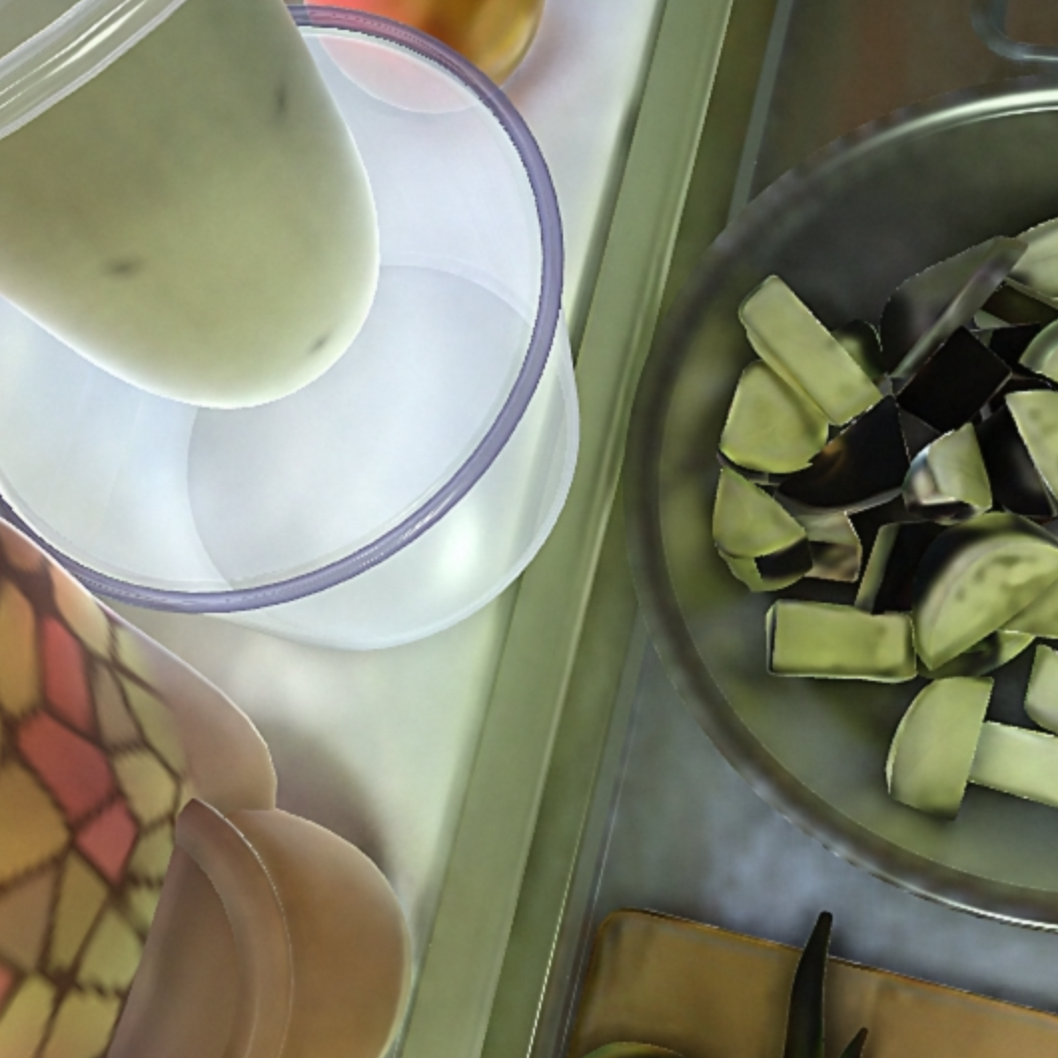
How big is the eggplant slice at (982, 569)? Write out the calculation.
Actual span ≈ 5.0 cm
Opposite edges: (912, 628), (1036, 525)
Span in pixels = √((1036 − 912)² + (628 − 525)²) = 161 px
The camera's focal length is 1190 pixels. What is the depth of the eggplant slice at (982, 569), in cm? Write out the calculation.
Distance from the camera = focal length × actual span ÷ span in pixels = 1190 × 5.0 ÷ 161 = 37.0 cm
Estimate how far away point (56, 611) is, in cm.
20.8
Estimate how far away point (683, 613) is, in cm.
37.0
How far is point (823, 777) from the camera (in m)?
0.366
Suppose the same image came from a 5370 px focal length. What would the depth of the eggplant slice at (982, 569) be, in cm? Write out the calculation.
Distance from the camera = focal length × actual span ÷ span in pixels = 5370 × 5.0 ÷ 161 = 166.8 cm
